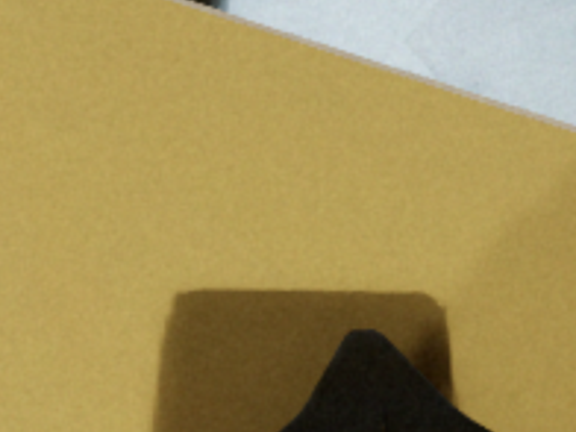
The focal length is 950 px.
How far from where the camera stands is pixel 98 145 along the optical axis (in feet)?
0.57

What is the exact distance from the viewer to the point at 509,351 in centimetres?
14.4

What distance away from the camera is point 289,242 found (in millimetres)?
158

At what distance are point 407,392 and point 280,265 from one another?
0.06 meters

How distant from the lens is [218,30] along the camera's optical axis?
0.20 meters

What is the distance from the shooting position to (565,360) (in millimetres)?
143

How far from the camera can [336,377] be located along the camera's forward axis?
0.10m

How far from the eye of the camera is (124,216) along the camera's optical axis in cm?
15.9

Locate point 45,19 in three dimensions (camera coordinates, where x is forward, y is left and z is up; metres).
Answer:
(0.201, 0.050, 0.040)

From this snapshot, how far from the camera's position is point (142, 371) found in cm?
13.6

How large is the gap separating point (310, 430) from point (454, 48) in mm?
455

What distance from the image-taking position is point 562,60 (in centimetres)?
49.8

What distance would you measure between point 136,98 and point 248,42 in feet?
0.10

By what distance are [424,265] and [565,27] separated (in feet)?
1.23

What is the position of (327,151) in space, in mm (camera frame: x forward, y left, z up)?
(176, -7, 12)

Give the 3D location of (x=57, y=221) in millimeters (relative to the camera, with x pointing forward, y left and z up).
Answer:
(157, 38, -1)
